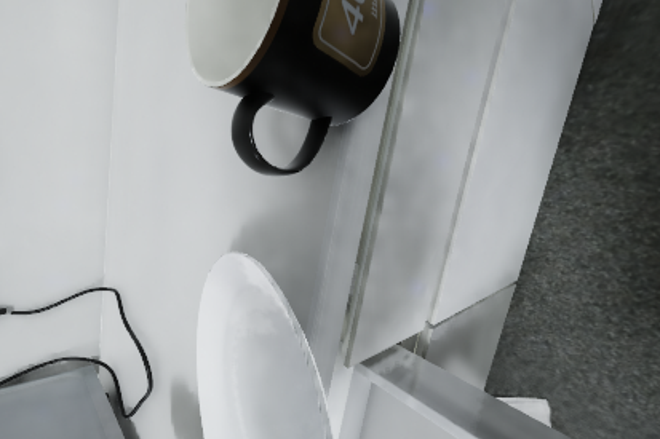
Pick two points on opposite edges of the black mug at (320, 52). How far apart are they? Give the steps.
Real span ≈ 12.0 cm
Edges: (187, 52), (397, 52)
Span in the image = 397 − 187 = 210 px
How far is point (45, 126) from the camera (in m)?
0.53
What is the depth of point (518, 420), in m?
0.31
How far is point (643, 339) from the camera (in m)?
0.74
